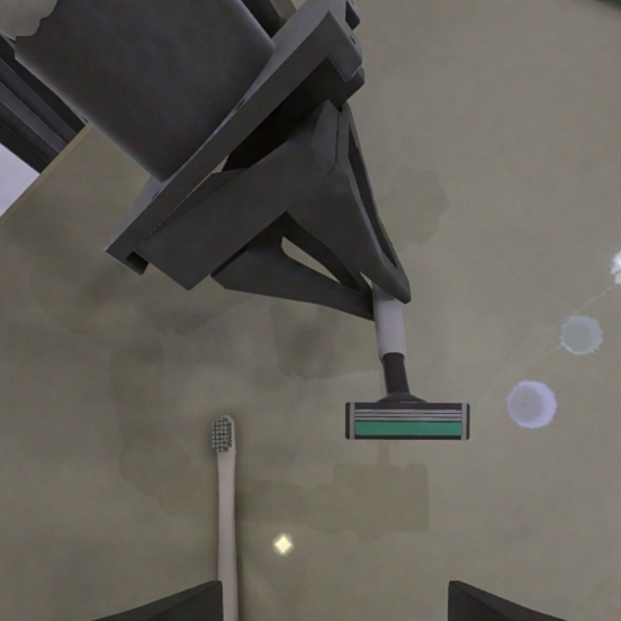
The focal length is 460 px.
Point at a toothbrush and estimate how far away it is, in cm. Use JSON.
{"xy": [221, 428], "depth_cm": 26.1}
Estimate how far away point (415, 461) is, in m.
0.264
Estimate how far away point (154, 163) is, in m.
0.136
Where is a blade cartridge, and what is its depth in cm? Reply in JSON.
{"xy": [358, 426], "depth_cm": 14.0}
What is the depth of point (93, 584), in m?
0.270
